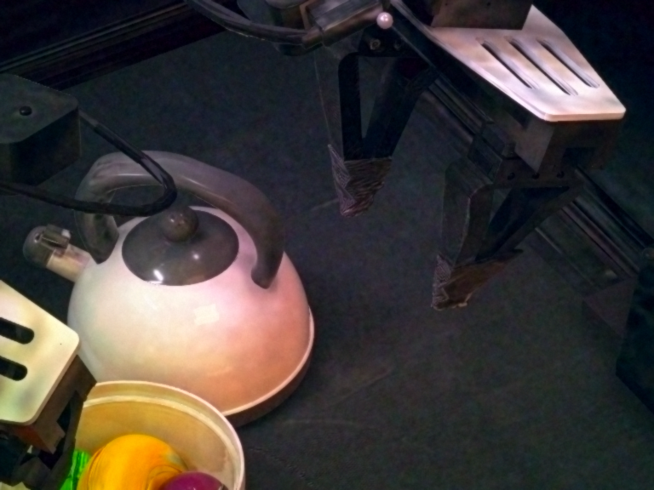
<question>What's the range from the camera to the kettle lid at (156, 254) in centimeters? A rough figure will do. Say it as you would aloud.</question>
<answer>one hundred twenty-three centimetres</answer>
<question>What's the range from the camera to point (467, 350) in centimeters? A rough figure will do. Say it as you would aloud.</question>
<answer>one hundred twenty-nine centimetres</answer>
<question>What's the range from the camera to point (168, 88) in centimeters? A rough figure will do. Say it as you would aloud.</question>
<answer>one hundred forty-six centimetres</answer>
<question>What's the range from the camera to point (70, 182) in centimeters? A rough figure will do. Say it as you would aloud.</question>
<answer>one hundred forty centimetres</answer>
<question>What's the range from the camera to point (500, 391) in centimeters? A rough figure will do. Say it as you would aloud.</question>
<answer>one hundred twenty-six centimetres</answer>
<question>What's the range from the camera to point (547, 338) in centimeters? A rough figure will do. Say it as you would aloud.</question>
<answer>one hundred twenty-nine centimetres</answer>
